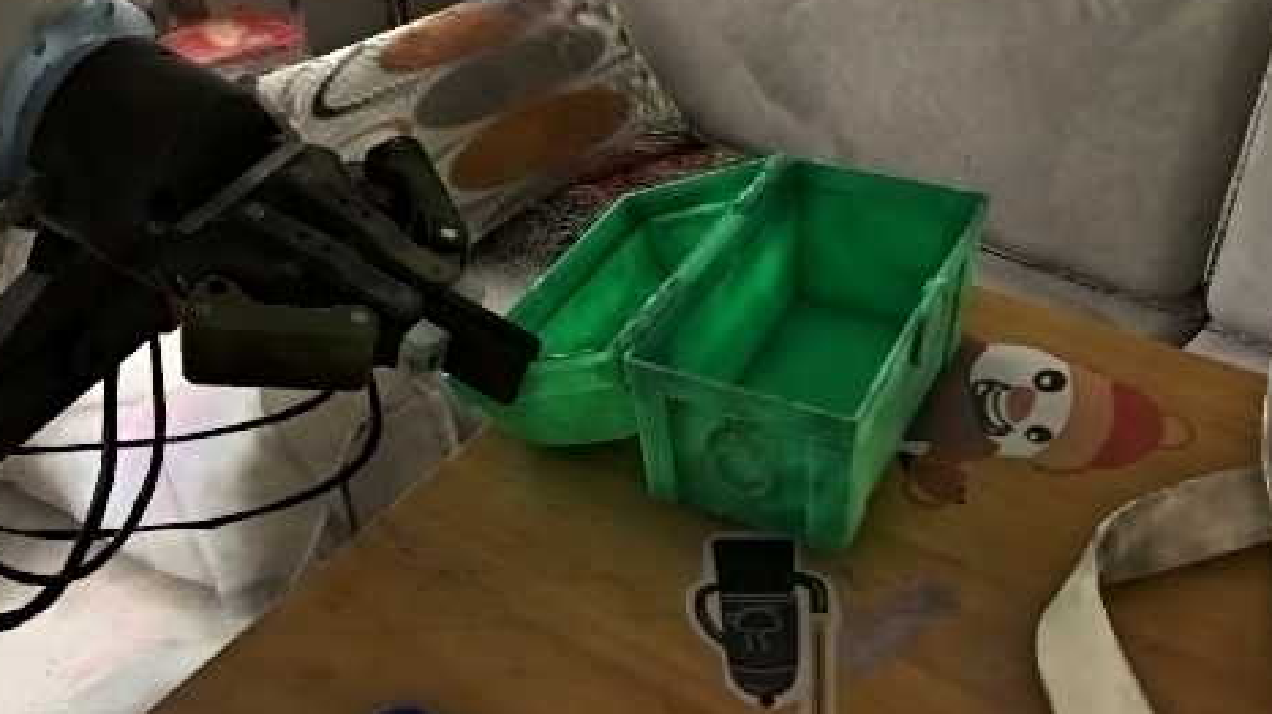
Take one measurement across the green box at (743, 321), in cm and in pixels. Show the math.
True size ~ 15.1 cm
Edges: (556, 262), (933, 381)
Size in the image = sqrt((933 - 556)**2 + (381 - 262)**2) = 395 px
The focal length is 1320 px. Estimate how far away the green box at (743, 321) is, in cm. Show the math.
Depth = focal length * true size / size in the image = 1320 * 15.1 / 395 = 50.5 cm
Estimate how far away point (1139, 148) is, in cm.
131.9
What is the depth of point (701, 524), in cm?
43.7
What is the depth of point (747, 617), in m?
0.405
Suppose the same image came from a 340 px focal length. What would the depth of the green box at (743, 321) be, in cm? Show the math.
Depth = focal length * true size / size in the image = 340 * 15.1 / 395 = 13.0 cm
